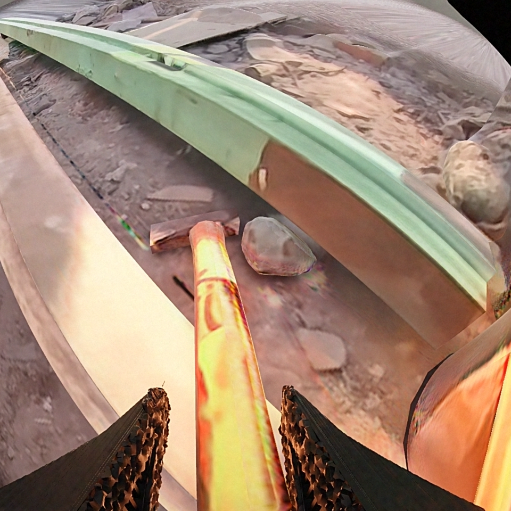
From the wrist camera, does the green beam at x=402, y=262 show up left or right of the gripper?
right

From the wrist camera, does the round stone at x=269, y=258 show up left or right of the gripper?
right

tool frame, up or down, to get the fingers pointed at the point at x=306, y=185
up

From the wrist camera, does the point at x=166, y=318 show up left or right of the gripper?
left

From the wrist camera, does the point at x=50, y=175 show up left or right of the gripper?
left

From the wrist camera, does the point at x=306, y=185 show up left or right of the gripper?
right

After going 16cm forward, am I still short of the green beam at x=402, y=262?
no

